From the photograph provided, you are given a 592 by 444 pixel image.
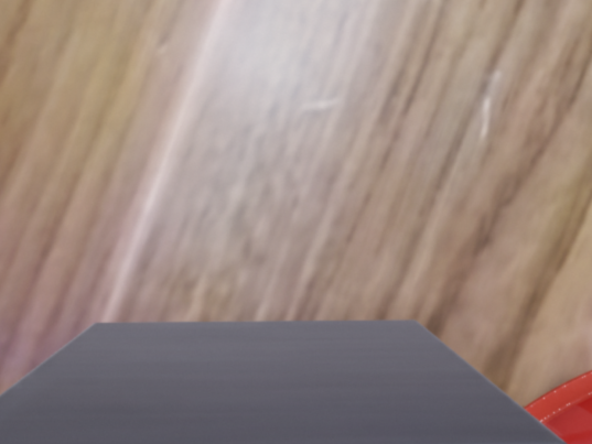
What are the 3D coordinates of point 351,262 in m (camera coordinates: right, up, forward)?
(0.012, -0.009, 0.140)

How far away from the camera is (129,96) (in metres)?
0.138

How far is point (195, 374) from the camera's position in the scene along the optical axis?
0.073 meters

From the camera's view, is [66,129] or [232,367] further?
[66,129]

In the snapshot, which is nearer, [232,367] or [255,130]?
[232,367]

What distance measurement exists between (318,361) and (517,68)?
9.4 centimetres

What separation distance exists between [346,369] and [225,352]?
0.017 metres

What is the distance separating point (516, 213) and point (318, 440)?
0.102 m

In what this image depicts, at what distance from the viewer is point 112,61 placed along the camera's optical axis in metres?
0.137

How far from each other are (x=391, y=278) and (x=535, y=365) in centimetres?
3.8

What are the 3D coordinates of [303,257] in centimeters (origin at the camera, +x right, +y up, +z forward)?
(0.2, -0.8, 14.0)

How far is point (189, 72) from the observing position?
138 millimetres

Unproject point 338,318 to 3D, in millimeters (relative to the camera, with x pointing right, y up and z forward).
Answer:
(9, -21, 140)

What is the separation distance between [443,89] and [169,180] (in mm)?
64

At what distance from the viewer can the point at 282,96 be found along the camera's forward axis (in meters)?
0.139

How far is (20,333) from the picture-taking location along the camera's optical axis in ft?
0.450

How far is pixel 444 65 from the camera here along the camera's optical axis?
14.0 cm

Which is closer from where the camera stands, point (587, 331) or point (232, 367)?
point (232, 367)

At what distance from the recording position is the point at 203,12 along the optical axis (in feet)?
0.453

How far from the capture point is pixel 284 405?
0.062m

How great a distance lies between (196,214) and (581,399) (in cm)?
9.4
